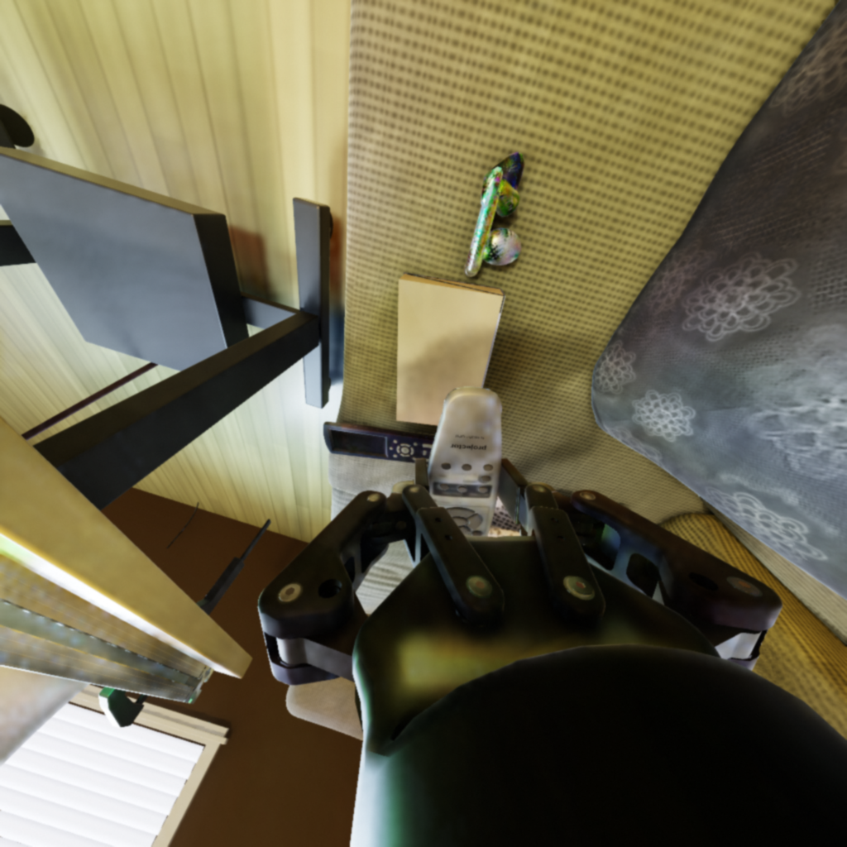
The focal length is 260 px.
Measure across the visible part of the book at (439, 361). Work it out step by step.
Real size ≈ 17.1 cm
Edges: (429, 424), (453, 280)
Apparent size = √((453 - 429)² + (424 - 280)²) = 146 px
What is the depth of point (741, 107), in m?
0.189
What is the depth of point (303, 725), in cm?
129.8
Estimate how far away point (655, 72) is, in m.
0.184
